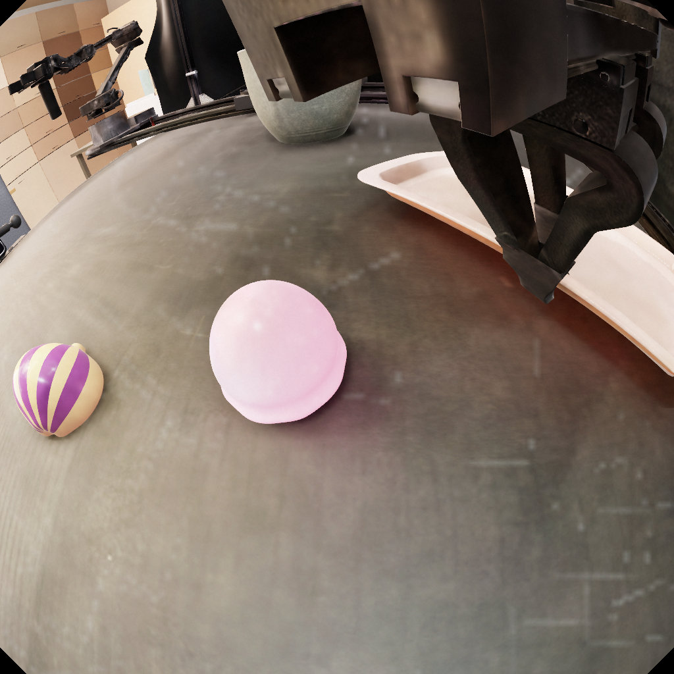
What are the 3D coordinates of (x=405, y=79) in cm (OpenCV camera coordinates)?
(0.5, -2.0, 1.8)

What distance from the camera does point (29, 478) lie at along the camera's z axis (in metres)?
0.085

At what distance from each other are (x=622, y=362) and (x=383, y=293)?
0.117m

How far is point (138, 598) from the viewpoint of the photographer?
0.062 m

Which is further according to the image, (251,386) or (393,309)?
(393,309)

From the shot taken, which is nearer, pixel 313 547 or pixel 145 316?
pixel 313 547

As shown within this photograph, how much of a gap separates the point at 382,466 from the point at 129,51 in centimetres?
106.1

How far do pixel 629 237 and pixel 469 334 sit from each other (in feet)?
0.567

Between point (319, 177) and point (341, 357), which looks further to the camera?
point (319, 177)

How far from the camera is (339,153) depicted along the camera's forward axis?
25.1cm

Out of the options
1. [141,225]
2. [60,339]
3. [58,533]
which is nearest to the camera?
[58,533]

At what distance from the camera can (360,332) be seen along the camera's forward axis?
4.81 inches

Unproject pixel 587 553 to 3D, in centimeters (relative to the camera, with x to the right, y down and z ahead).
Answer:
(7.9, 6.9, 6.0)

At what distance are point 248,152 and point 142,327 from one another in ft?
0.781

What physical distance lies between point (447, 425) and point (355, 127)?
0.346 metres

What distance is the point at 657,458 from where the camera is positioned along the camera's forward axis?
7.2 centimetres

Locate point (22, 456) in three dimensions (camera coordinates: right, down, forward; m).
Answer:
(-0.154, 0.058, 0.091)

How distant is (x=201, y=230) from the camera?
18.5 cm

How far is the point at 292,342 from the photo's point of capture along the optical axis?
0.077 m

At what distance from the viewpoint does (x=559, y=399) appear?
9.5 cm

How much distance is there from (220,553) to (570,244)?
0.131m

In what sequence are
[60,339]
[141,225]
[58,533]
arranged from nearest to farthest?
1. [58,533]
2. [60,339]
3. [141,225]

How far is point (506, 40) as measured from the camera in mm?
11
